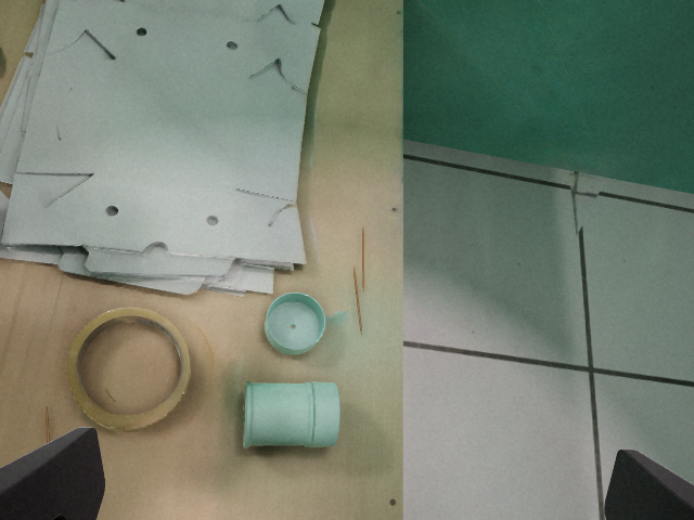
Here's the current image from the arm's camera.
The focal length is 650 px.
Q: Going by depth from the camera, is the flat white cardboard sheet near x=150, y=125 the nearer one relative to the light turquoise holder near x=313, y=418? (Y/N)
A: N
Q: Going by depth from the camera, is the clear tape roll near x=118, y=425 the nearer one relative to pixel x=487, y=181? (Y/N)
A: Y
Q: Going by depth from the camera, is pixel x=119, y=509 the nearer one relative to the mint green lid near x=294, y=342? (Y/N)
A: Y
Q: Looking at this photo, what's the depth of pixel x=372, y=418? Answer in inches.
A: 20.8 inches
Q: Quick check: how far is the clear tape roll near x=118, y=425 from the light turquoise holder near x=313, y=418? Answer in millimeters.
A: 141 millimeters
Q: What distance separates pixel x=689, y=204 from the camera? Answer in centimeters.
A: 106.3 centimeters
